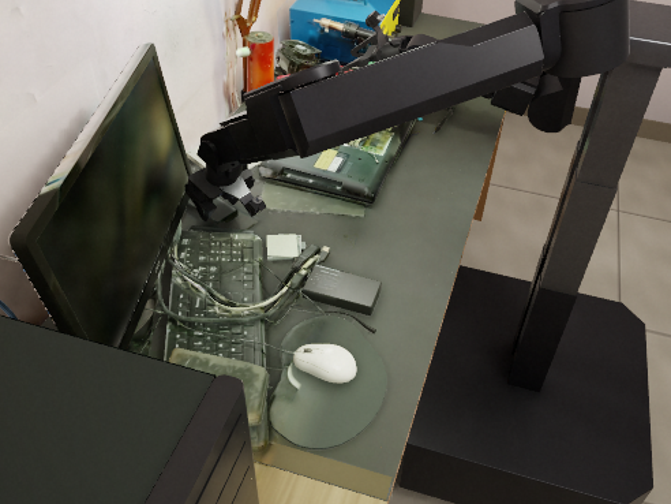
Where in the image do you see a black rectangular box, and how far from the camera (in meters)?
[332,283], 1.115 meters

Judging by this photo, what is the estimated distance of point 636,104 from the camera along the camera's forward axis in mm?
1018

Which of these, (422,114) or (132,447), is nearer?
(132,447)

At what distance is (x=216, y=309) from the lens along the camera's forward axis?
1.068 metres

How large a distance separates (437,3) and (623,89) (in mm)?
1922

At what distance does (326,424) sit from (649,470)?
0.898 meters

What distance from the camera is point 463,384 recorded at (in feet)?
5.213

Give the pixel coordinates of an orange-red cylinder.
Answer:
[265, 60]

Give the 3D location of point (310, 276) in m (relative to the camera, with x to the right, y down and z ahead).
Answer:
(-0.043, 0.042, 1.126)

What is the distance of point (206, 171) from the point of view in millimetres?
1146

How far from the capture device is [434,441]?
1479 mm

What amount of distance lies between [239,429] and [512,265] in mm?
1830

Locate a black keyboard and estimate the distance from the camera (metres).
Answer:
(221,250), 1.170 metres

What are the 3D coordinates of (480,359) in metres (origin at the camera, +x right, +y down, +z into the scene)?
(0.373, 0.275, 1.642)

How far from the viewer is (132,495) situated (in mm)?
483

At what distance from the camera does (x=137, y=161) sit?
1.003m

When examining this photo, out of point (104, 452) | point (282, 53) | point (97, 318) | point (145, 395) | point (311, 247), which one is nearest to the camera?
point (104, 452)

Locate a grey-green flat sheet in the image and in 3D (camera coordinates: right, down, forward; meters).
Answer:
(303, 198), at (-0.064, -0.109, 1.309)

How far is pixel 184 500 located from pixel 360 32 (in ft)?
4.411

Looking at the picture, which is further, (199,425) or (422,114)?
(422,114)

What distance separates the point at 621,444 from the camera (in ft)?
4.834

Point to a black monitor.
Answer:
(117, 209)

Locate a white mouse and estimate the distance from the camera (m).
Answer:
(321,359), 0.984 m
